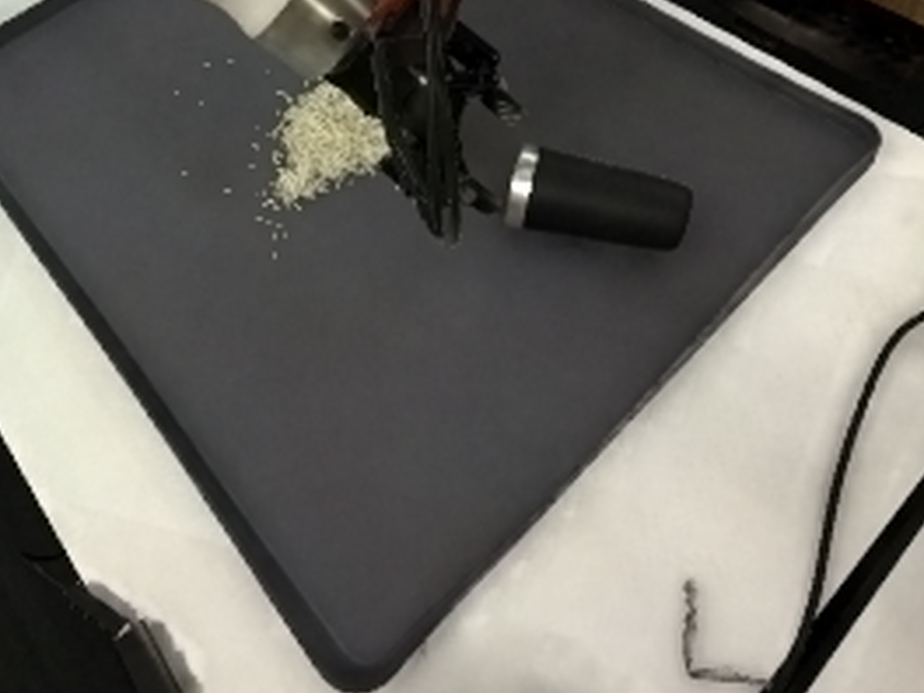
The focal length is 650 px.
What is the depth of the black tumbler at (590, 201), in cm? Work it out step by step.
Actual span: about 14.3 cm
Opposite edges: (511, 182), (688, 226)
Span in pixels = sqrt((688 - 511)^2 + (226 - 182)^2) = 182 px
Distance = focal length * actual span / span in pixels = 650 * 14.3 / 182 = 51.1 cm
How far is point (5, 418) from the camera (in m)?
0.558
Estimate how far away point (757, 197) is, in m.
0.573
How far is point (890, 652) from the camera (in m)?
0.401
